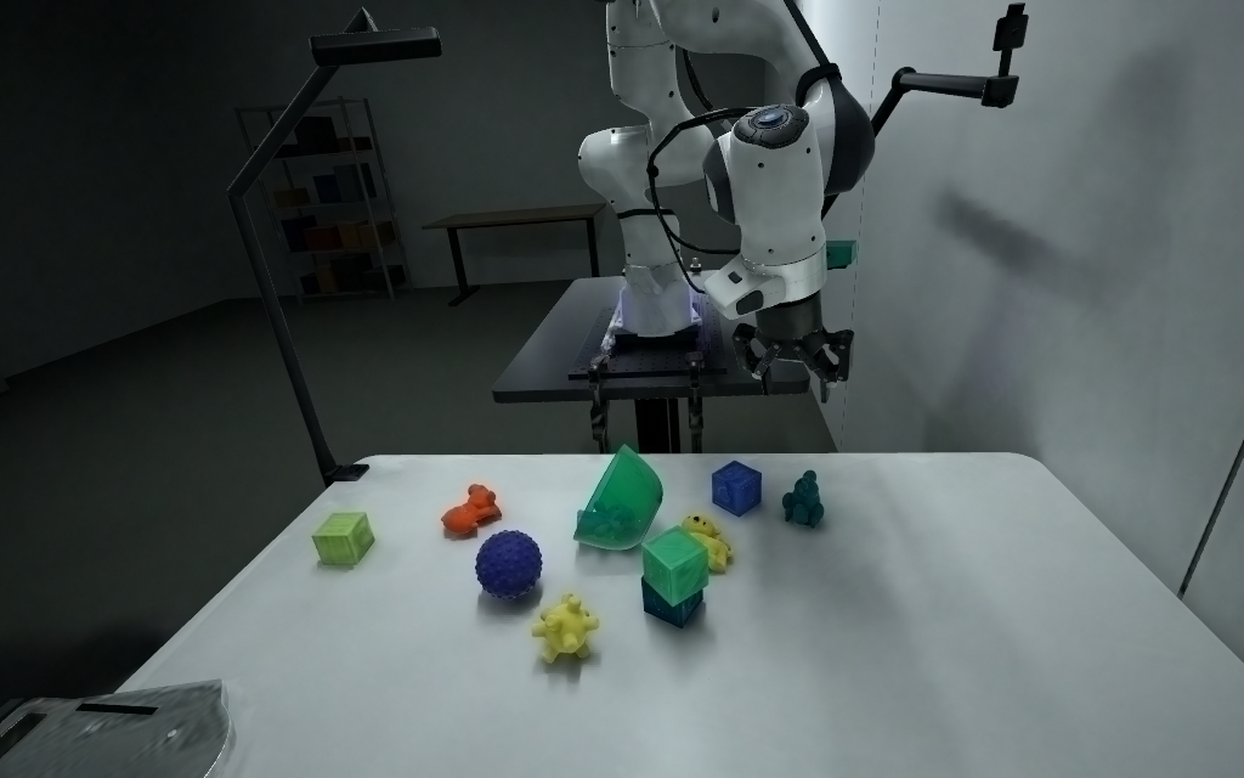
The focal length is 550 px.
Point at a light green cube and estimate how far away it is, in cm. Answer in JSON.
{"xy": [349, 539], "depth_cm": 78.1}
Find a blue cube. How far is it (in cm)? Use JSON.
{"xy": [736, 497], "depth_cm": 81.0}
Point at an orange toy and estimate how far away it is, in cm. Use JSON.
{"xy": [474, 509], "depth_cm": 84.9}
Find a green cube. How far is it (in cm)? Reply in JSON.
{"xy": [684, 556], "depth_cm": 60.3}
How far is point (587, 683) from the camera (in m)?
0.592
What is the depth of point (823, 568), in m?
0.716
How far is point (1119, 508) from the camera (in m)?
0.720
